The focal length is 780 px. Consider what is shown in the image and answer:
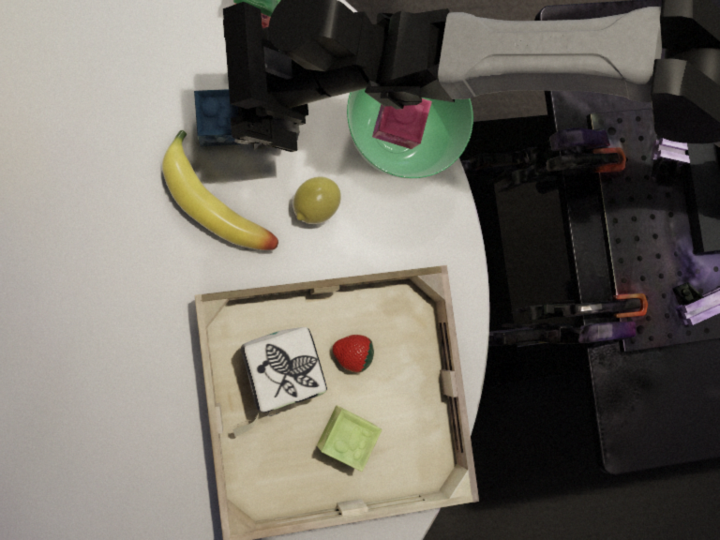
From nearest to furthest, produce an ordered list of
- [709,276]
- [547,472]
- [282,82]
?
1. [282,82]
2. [709,276]
3. [547,472]

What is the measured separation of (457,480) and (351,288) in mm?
262

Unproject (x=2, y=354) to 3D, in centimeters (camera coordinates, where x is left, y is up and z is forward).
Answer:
(41.2, -9.8, 89.7)

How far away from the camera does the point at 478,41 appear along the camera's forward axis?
2.212 feet

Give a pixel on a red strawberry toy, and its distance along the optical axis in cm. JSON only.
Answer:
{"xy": [360, 354], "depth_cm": 91.6}

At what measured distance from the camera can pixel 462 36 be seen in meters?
0.681

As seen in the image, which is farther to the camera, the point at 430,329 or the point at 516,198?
the point at 516,198

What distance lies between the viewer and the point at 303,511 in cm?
92.9

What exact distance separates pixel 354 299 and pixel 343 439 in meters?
0.171

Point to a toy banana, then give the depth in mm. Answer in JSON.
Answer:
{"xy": [193, 200], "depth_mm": 907}

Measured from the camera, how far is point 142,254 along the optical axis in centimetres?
93.0

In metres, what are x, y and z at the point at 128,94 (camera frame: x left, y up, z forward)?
(0.280, 0.213, 0.943)

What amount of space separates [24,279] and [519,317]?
3.762ft

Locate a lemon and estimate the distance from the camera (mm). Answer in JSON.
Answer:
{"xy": [314, 203], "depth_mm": 915}

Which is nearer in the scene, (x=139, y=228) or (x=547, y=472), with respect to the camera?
(x=139, y=228)

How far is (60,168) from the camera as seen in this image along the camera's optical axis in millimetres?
924

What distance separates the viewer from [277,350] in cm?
86.4

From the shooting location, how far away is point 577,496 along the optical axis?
1.754m

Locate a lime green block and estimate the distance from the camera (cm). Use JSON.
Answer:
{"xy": [353, 447], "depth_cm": 89.5}

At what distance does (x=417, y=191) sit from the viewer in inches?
38.92

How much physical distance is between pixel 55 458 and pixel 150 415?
0.378 feet
